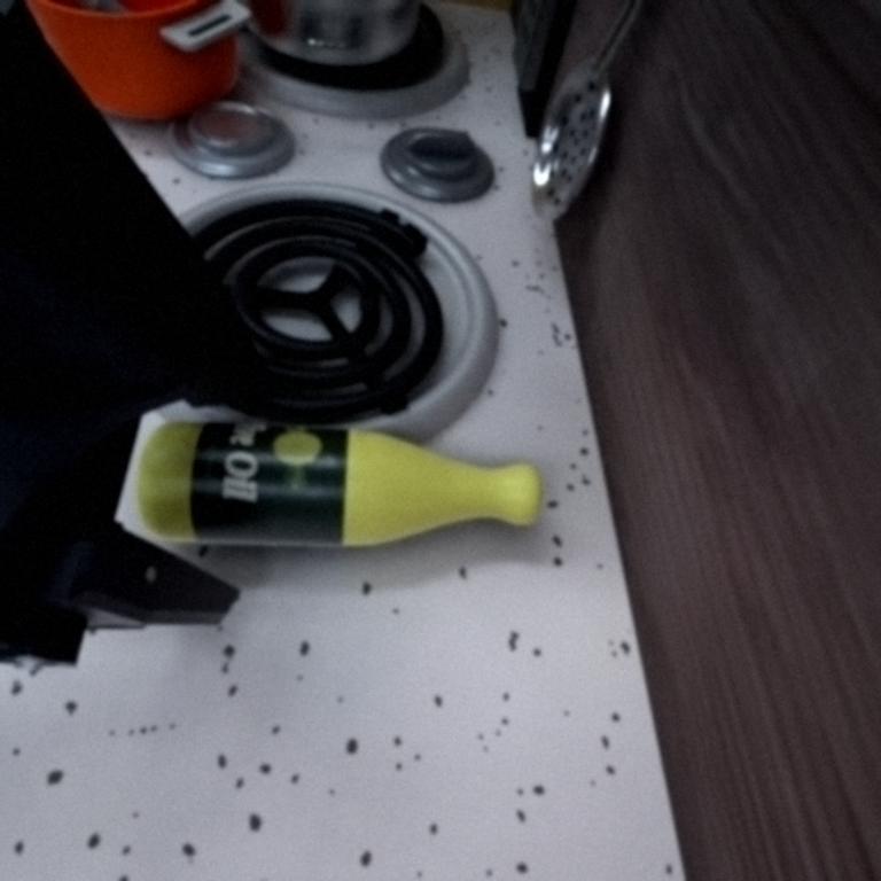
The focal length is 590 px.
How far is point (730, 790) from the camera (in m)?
0.130
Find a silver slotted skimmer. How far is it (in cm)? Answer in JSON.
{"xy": [567, 135], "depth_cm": 23.7}
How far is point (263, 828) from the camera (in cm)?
13.7
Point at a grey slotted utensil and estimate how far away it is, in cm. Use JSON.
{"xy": [545, 15], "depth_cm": 26.4}
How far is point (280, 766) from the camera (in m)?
0.144
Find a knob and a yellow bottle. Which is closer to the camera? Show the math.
Knob: at (446, 176), depth ≈ 27.1 cm
Yellow bottle: at (182, 500), depth ≈ 14.6 cm
Comparison: 14.6 < 27.1
Answer: yellow bottle
